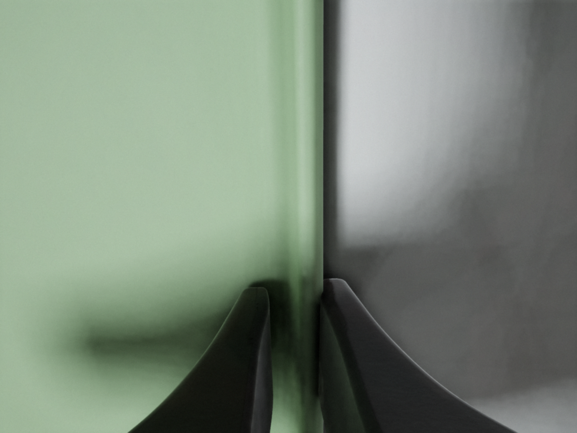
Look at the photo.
So how far is the point at <259, 24> from the point at <13, 298> in m?
0.078

So how far is the point at <513, 12> from the point at <23, 282> in m?
0.110

So how far is the point at <445, 407> from the point at <212, 80> in m?
0.067

